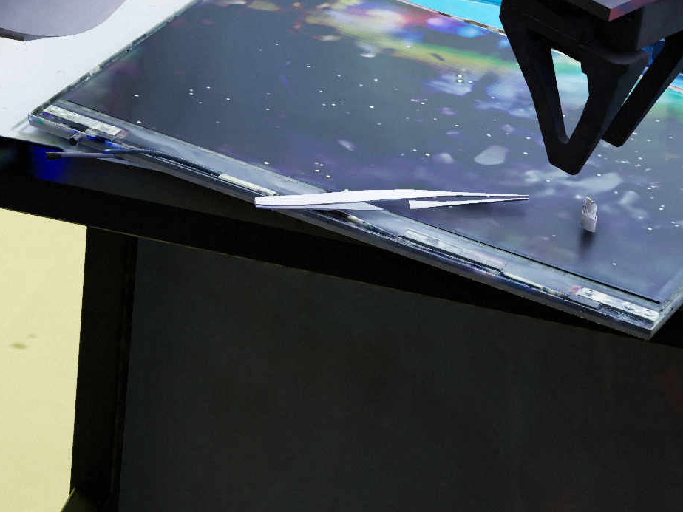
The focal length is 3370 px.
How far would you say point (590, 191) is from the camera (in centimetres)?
151.1

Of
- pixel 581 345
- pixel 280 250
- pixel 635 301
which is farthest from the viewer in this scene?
pixel 581 345

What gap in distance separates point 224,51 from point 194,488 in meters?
0.84

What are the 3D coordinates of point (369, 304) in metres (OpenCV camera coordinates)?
(0.019, 0.033, 2.287)

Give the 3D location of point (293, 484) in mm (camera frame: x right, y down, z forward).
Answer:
(-34, 161, 2373)

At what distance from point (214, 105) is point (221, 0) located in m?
0.11

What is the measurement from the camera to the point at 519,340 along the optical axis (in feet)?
7.45

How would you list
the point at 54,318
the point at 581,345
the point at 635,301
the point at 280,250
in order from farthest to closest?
the point at 54,318 > the point at 581,345 > the point at 280,250 > the point at 635,301

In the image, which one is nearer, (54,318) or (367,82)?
(367,82)

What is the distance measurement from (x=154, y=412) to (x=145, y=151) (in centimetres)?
88.2

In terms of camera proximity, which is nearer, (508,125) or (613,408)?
(508,125)

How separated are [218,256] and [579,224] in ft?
2.74

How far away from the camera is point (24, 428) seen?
270.4 centimetres

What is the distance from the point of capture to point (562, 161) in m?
1.45

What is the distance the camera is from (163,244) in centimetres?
230.4

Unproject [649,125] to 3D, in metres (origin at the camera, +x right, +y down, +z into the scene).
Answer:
(0.144, -0.061, 1.574)

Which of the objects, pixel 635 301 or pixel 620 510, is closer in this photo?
pixel 635 301

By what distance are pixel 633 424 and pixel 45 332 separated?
0.71 m

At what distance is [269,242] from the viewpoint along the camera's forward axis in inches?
60.44

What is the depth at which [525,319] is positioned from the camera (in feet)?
7.42

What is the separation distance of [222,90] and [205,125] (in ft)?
0.12

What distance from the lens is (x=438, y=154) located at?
60.18 inches

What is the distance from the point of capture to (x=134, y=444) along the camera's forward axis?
2389mm
